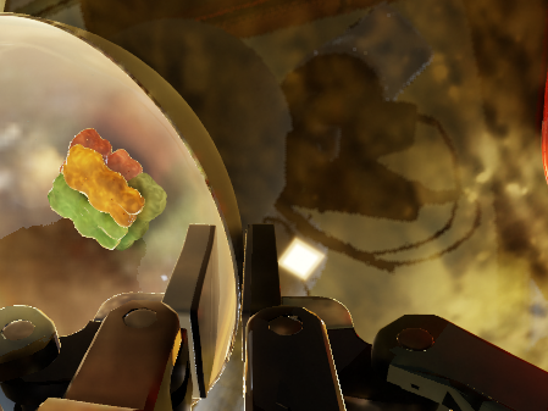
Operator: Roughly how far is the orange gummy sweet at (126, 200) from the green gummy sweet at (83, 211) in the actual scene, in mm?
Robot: My estimate is 18 millimetres.
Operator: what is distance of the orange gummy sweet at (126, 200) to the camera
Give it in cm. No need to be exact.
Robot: Around 13 centimetres.
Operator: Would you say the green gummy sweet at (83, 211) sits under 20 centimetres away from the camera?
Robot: Yes.
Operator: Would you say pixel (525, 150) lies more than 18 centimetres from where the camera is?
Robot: No.
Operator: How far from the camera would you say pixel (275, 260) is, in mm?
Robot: Maybe 87 millimetres.
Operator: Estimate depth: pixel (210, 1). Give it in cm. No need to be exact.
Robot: 13 centimetres from the camera.
